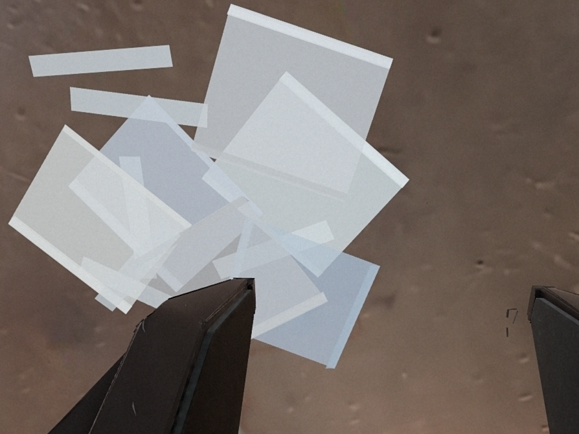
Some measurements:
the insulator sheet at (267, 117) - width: 1.4 inches
